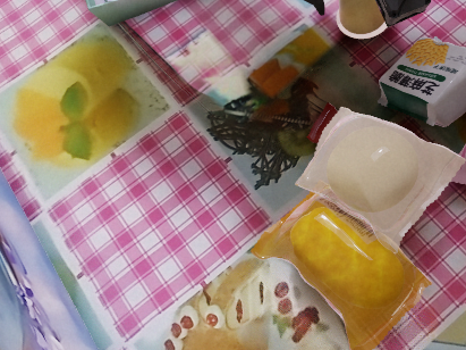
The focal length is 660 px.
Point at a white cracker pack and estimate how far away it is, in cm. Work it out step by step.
Position in the image: (443, 73)
Endpoints: (419, 119), (450, 43)
Size in pixels = sqrt((450 - 419)^2 + (119 - 43)^2) = 82 px
Physical size: about 5.9 cm
Distance = focal length * physical size / size in pixels = 660 * 5.9 / 82 = 47.5 cm
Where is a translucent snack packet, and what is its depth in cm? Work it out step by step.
Position in the image: (378, 184)
Endpoints: (350, 212), (405, 128)
Size in pixels = sqrt((405 - 350)^2 + (212 - 128)^2) = 100 px
Physical size: about 6.4 cm
Distance = focal length * physical size / size in pixels = 660 * 6.4 / 100 = 42.2 cm
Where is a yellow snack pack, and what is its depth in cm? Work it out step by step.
Position in the image: (358, 290)
Endpoints: (289, 213), (397, 322)
Size in pixels = sqrt((397 - 289)^2 + (322 - 213)^2) = 153 px
Physical size: about 9.6 cm
Distance = focal length * physical size / size in pixels = 660 * 9.6 / 153 = 41.4 cm
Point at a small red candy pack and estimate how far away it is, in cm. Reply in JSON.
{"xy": [316, 133], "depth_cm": 47.5}
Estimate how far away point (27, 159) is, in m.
0.519
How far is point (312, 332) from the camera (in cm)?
42.5
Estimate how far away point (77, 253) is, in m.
0.475
